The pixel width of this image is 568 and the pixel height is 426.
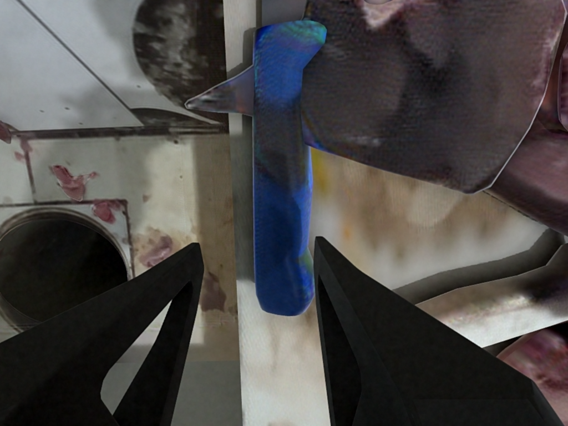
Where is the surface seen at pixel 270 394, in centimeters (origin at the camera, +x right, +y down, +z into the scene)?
(-0.8, 10.7, 17.0)

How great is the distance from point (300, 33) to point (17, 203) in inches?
21.85

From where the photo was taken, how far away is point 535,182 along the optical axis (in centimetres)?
13.4

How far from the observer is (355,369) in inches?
3.34

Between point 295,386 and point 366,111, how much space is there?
15.5 cm

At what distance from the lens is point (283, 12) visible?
12.5 cm

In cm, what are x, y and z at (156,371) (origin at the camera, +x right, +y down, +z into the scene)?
(-3.8, 4.8, 8.7)

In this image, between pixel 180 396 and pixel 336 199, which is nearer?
pixel 336 199

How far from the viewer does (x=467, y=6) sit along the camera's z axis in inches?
4.69

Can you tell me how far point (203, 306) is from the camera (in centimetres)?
48.0

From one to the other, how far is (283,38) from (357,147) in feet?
0.174

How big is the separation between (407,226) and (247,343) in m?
0.110

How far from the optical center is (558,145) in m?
0.131

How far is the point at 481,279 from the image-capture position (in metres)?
0.157

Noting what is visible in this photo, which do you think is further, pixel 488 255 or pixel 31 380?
pixel 488 255

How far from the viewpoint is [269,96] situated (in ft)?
0.390

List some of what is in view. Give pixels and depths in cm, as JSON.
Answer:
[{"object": "blue handled knife", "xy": [298, 38], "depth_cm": 11.3}]

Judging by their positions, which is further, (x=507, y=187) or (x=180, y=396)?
(x=180, y=396)
